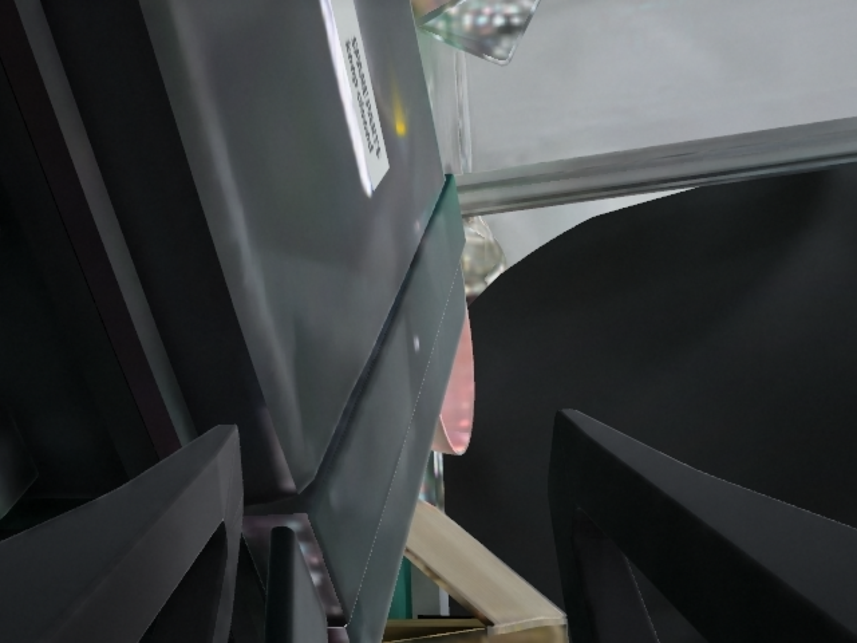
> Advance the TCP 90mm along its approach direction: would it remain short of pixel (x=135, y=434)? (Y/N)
N
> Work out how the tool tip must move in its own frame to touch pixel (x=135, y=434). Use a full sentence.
The fingertips will meet pixel (x=135, y=434) after a gripper-frame move of 48mm to the left, 22mm down and 38mm forward.
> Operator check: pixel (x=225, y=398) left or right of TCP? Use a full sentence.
Compared with the jaws, pixel (x=225, y=398) is off to the left.
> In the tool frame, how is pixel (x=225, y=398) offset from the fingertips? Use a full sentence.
The hand-frame displacement from the fingertips to pixel (x=225, y=398) is 31mm to the left, 15mm down and 40mm forward.
